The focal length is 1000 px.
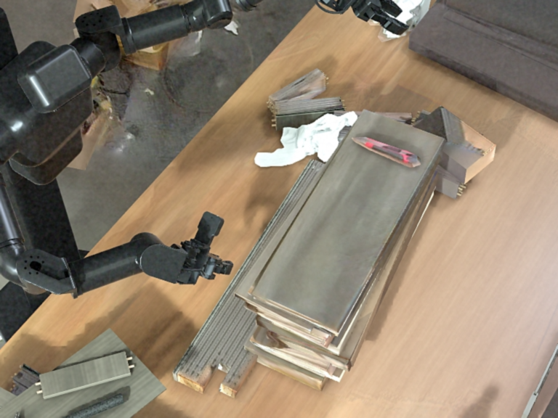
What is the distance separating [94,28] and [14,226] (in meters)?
0.542

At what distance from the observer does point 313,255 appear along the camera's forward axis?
244.9 cm

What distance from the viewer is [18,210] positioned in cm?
279.4

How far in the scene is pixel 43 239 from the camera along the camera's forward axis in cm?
294.5

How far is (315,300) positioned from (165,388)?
410 mm

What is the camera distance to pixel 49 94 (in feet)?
7.327

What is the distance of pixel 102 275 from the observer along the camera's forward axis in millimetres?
2230

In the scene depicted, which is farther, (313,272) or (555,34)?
(555,34)

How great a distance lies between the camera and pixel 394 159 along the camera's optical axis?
8.578 ft

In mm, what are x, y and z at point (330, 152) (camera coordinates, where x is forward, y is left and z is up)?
(2903, -149, 165)

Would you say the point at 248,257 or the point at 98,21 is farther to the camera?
the point at 248,257

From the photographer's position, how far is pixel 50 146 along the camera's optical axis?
2.415 meters

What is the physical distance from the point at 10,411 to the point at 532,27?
77.39 inches

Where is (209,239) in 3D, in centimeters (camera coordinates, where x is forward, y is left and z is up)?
(237.2, 16.4, -7.1)

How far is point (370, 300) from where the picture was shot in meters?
2.520

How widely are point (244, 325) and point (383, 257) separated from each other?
0.397m

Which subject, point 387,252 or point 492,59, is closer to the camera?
point 387,252
